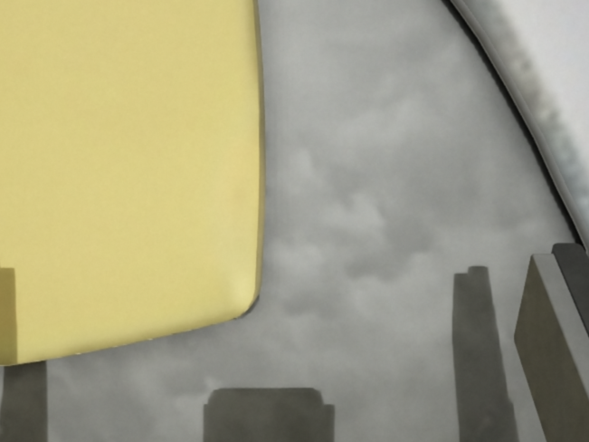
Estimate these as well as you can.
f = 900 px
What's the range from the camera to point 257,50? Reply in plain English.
Maybe 18.1 cm.
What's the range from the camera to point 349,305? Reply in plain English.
Maybe 20.7 cm.
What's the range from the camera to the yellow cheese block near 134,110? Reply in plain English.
Maybe 17.9 cm.
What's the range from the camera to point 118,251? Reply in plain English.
Maybe 18.1 cm.
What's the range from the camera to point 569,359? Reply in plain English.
Maybe 11.6 cm.
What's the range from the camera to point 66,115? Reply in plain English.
Maybe 17.8 cm.
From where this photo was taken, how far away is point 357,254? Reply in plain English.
That's 20.6 cm.
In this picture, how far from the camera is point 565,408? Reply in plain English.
Maybe 11.8 cm.
